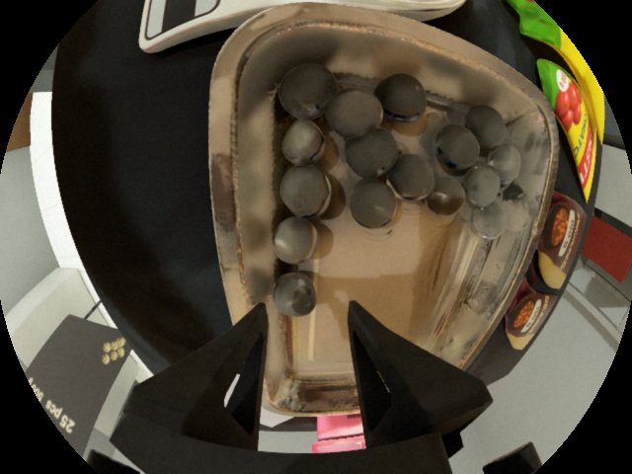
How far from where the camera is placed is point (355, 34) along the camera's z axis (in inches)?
2.62

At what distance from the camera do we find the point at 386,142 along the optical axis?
99 mm

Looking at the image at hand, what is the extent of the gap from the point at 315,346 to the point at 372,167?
0.168 m

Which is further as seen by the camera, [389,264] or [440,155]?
[389,264]

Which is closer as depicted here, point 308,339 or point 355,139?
point 355,139

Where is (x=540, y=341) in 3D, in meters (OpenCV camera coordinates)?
(1.535, 0.712, 0.828)

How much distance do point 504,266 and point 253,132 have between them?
0.202 metres

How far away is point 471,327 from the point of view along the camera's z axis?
0.542 ft

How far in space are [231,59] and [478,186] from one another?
152mm

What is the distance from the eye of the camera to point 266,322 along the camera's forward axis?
0.103m

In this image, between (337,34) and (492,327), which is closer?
(337,34)

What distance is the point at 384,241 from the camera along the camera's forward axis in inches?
5.96

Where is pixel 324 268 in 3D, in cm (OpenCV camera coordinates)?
(0.6, 2.2, 15.8)

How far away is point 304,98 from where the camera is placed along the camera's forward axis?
89 millimetres

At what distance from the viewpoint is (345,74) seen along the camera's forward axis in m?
0.102

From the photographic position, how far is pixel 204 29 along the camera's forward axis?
0.255 feet

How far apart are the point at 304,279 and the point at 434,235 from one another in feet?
0.332
